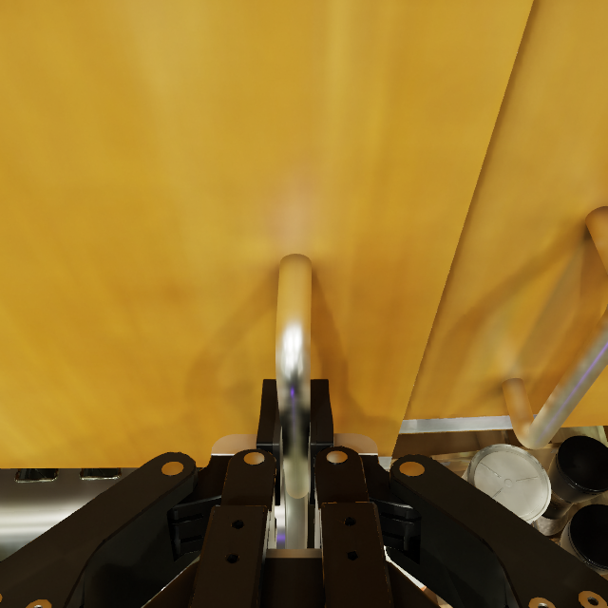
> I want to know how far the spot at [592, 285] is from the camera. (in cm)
about 20.0 centimetres
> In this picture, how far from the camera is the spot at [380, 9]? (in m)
about 0.106 metres
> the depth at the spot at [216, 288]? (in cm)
about 17.0 centimetres
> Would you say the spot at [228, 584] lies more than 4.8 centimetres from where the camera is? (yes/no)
yes
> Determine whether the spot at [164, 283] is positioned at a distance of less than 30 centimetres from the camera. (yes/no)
yes
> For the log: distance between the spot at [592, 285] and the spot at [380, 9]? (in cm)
about 13.3 centimetres
